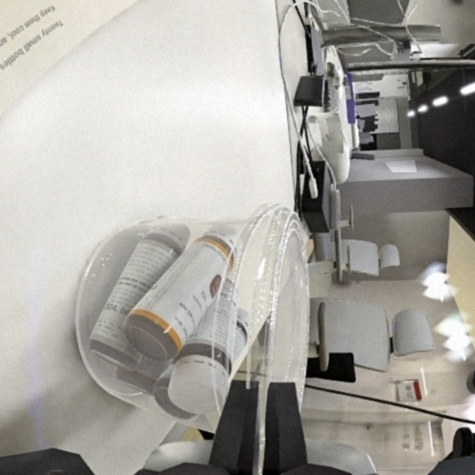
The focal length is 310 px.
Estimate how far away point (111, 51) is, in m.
0.134
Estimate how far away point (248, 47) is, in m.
0.328
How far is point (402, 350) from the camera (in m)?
1.259
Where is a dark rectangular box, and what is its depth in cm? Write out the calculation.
Pixel: (315, 88)
Edges: (295, 91), (324, 91)
Size in pixels = 324 - 295 = 29 px
Physical size ~ 5.2 cm
Depth = focal length * physical size / size in pixels = 310 * 5.2 / 29 = 55.6 cm
